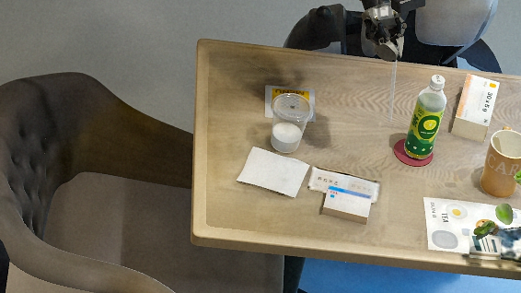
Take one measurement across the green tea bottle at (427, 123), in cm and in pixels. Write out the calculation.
Physical size ≈ 6.4 cm
Endpoints: (411, 118), (439, 127)
Apparent size = sqrt((439 - 411)^2 + (127 - 118)^2) = 29 px
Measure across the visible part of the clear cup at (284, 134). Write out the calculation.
Physical size ≈ 6.5 cm
Endpoints: (271, 132), (300, 138)
Apparent size = sqrt((300 - 271)^2 + (138 - 132)^2) = 30 px
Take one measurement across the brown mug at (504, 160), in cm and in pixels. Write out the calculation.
Physical size ≈ 15.0 cm
Endpoints: (492, 196), (515, 131)
Apparent size = sqrt((515 - 492)^2 + (196 - 131)^2) = 69 px
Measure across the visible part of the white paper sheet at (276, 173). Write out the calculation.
Physical size ≈ 12.8 cm
Endpoints: (245, 163), (302, 181)
Apparent size = sqrt((302 - 245)^2 + (181 - 163)^2) = 60 px
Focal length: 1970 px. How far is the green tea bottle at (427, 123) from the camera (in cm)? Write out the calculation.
Depth = focal length * physical size / apparent size = 1970 * 6.4 / 29 = 434.8 cm
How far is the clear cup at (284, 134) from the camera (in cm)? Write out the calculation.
Depth = focal length * physical size / apparent size = 1970 * 6.5 / 30 = 426.8 cm
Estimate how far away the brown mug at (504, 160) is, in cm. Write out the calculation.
Depth = focal length * physical size / apparent size = 1970 * 15.0 / 69 = 428.3 cm
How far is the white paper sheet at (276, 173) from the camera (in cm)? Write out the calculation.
Depth = focal length * physical size / apparent size = 1970 * 12.8 / 60 = 420.3 cm
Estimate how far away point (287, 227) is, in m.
4.141
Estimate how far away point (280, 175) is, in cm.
424.8
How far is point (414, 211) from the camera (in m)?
4.243
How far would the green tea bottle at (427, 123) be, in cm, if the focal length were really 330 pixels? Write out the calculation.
Depth = focal length * physical size / apparent size = 330 * 6.4 / 29 = 72.8 cm
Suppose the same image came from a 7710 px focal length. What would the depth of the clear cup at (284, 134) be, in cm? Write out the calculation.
Depth = focal length * physical size / apparent size = 7710 * 6.5 / 30 = 1670.5 cm
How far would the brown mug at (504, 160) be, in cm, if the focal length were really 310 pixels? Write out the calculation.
Depth = focal length * physical size / apparent size = 310 * 15.0 / 69 = 67.4 cm
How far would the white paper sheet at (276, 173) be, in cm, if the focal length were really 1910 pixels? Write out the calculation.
Depth = focal length * physical size / apparent size = 1910 * 12.8 / 60 = 407.5 cm
